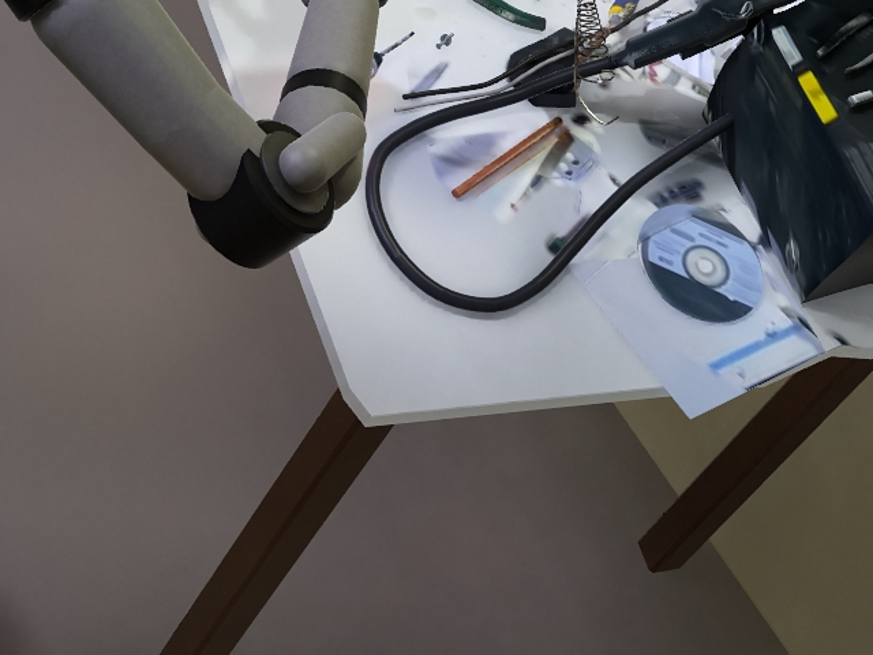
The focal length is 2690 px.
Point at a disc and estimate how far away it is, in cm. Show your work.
Pixel: (723, 272)
Endpoints: (650, 214), (748, 312)
Apparent span = √((748 - 650)² + (312 - 214)²) = 139 px
Real span ≈ 12.1 cm
Depth = focal length × real span / apparent span = 2690 × 12.1 / 139 = 234.2 cm
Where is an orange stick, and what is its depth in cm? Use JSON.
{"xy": [471, 184], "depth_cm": 229.0}
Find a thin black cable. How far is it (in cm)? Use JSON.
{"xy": [480, 86], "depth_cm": 235.6}
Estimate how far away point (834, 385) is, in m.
2.739
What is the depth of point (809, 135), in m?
2.316
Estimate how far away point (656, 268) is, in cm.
232.1
